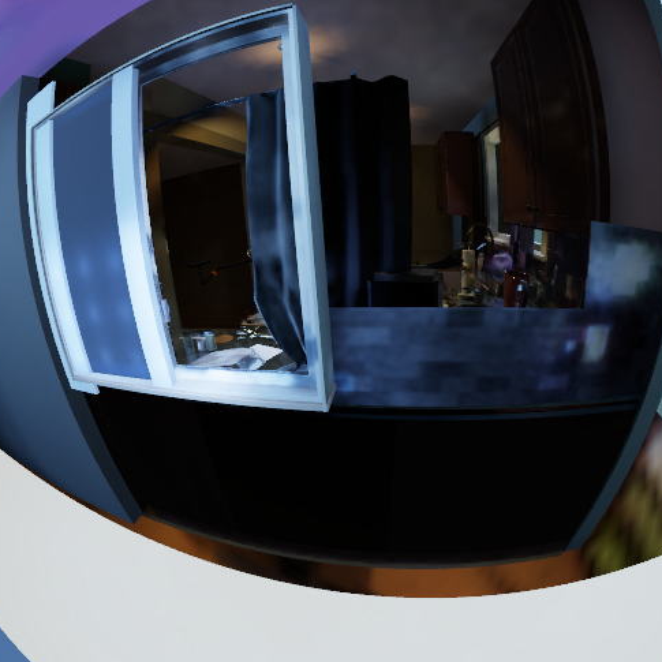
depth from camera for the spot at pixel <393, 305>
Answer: 867mm, roughly.
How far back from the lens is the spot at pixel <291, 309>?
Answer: I'd estimate 953mm.
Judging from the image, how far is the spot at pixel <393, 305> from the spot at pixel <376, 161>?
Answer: Looks like 384mm.
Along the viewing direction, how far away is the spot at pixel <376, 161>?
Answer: It's 772mm away.
